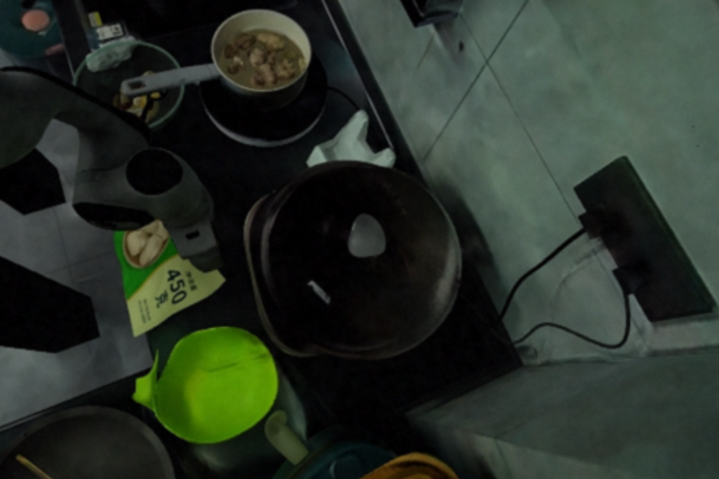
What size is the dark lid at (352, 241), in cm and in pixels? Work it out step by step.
Physical size: about 29.5 cm
Edges: (306, 178), (425, 339)
Size in the image = sqrt((425 - 306)^2 + (339 - 178)^2) = 200 px
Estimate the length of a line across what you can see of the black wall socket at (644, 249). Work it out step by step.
Physical size: about 17.3 cm
Edges: (596, 171), (685, 316)
Size in the image = sqrt((685 - 596)^2 + (316 - 171)^2) = 170 px
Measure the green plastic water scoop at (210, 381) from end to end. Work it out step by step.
Physical size: about 18.5 cm
Edges: (173, 348), (257, 422)
Size in the image = sqrt((257 - 173)^2 + (422 - 348)^2) = 112 px
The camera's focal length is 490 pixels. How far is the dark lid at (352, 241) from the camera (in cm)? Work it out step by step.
Depth = focal length * physical size / size in the image = 490 * 29.5 / 200 = 72.3 cm
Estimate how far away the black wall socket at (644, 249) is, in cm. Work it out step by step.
Depth = focal length * physical size / size in the image = 490 * 17.3 / 170 = 49.9 cm
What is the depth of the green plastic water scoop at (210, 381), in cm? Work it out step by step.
Depth = focal length * physical size / size in the image = 490 * 18.5 / 112 = 80.9 cm
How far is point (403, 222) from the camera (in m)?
0.716
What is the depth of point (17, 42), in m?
1.621
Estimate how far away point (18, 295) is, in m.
1.135
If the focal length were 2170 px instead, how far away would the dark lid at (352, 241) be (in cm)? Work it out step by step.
Depth = focal length * physical size / size in the image = 2170 * 29.5 / 200 = 320.1 cm
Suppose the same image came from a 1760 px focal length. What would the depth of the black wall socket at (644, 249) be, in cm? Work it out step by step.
Depth = focal length * physical size / size in the image = 1760 * 17.3 / 170 = 179.1 cm
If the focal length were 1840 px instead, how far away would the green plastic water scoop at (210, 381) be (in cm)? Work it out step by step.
Depth = focal length * physical size / size in the image = 1840 * 18.5 / 112 = 303.9 cm
